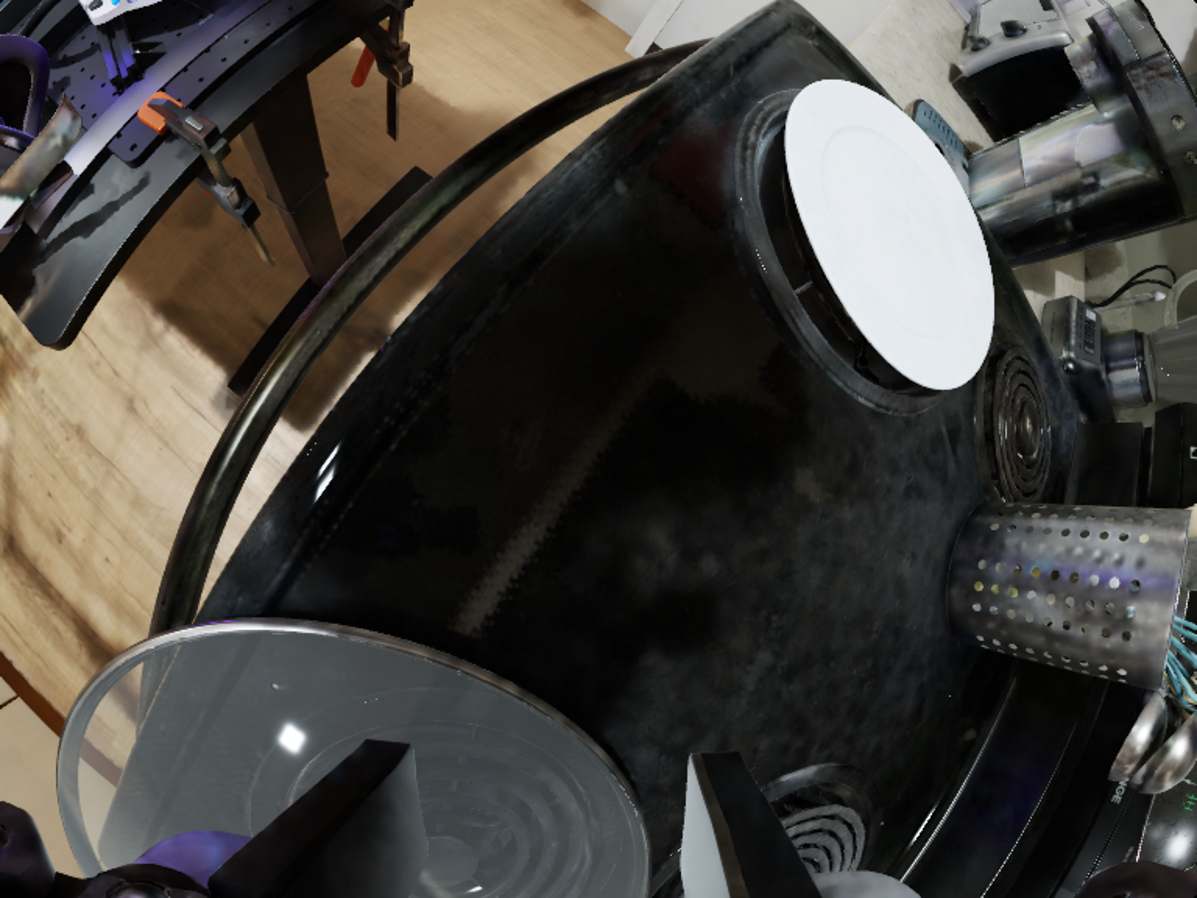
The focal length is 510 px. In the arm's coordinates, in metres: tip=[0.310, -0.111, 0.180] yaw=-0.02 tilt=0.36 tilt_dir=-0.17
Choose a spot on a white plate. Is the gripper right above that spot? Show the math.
White plate: at (921, 217)
Where the gripper would land: (456, 586)
Gap right in the image ≈ 0.304 m
Gap up in the image ≈ 0.227 m
Image right, in the arm's axes = (cos(yaw), sin(yaw)) = (cos(-0.02), sin(-0.02)) = (1.000, -0.020)
Image up, in the arm's axes = (-sin(yaw), cos(yaw)) = (0.020, 1.000)
Move = gap right × image right + gap up × image up = 0.304 × (1.000, -0.020) + 0.227 × (0.020, 1.000) = (0.309, 0.221) m
Target = tip + move = (0.310, -0.111) + (0.309, 0.221) = (0.619, 0.110) m
Length of the move = √(0.309² + 0.221²) = 0.380 m
Lined up (within 0.02 m)? 0.380 ≥ 0.02, so no
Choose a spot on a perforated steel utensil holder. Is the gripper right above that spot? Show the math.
Perforated steel utensil holder: at (1093, 546)
Where the gripper would land: (456, 586)
Gap right in the image ≈ 0.346 m
Gap up in the image ≈ -0.004 m
Image right, in the arm's axes = (cos(yaw), sin(yaw)) = (cos(-0.02), sin(-0.02)) = (1.000, -0.020)
Image up, in the arm's axes = (-sin(yaw), cos(yaw)) = (0.020, 1.000)
Move = gap right × image right + gap up × image up = 0.346 × (1.000, -0.020) + (-0.004) × (0.020, 1.000) = (0.346, -0.011) m
Target = tip + move = (0.310, -0.111) + (0.346, -0.011) = (0.656, -0.122) m
Length of the move = √(0.346² + (-0.011)²) = 0.346 m
Lined up (within 0.02 m)? 0.346 ≥ 0.02, so no
